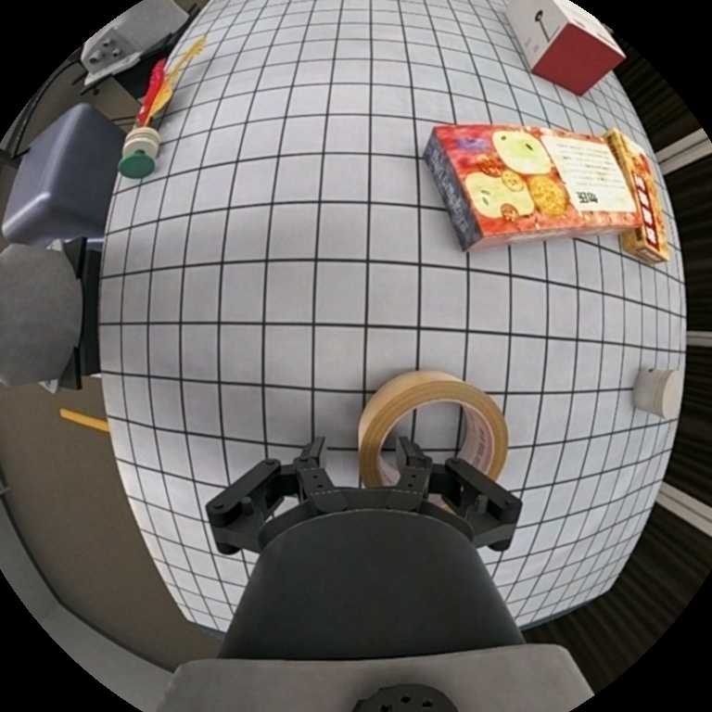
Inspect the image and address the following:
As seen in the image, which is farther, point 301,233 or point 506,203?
point 301,233

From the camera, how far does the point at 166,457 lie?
21.6cm

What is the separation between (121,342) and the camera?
0.21 meters

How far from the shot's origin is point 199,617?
0.783 ft

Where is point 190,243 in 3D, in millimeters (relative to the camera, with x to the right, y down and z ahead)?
(-139, -95, 200)

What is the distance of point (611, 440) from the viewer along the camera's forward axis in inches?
8.35

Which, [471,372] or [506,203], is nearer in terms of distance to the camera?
[506,203]

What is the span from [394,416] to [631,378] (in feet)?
0.92

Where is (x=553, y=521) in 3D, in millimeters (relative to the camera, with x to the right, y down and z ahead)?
(212, 178, 220)

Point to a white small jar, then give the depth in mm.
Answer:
[644, 393], 188 mm

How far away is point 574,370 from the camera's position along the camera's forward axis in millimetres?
206

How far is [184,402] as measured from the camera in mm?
211

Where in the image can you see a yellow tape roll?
(414, 389)

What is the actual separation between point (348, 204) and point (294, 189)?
4.6 cm

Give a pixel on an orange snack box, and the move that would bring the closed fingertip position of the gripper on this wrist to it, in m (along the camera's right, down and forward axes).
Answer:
[561,167], offset (0.159, -0.217, -0.042)

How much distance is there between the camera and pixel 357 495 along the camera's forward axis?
0.12 metres

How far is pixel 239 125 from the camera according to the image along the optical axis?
0.19 meters

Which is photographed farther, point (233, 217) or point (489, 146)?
point (233, 217)

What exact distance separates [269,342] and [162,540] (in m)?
0.27

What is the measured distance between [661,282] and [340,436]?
41.4 cm
